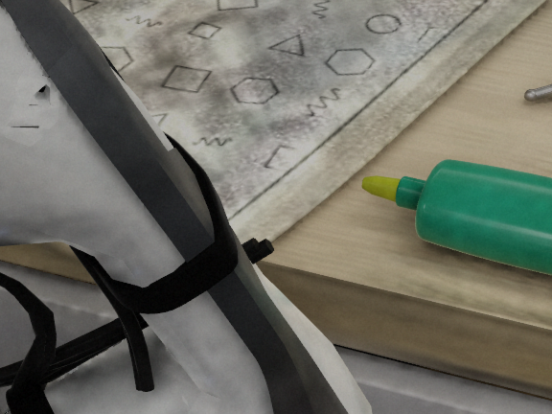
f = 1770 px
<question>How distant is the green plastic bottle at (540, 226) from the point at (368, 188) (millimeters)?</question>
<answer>My estimate is 80 millimeters.</answer>
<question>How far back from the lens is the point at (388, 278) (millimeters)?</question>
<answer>It's 743 millimeters away.</answer>
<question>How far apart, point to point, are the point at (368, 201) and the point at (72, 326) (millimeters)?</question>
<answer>That's roughly 149 millimeters.</answer>
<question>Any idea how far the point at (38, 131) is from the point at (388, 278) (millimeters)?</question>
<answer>Roughly 307 millimeters in a straight line.</answer>
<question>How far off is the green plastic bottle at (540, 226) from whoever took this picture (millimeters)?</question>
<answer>The green plastic bottle at (540, 226) sits about 723 millimeters away.</answer>
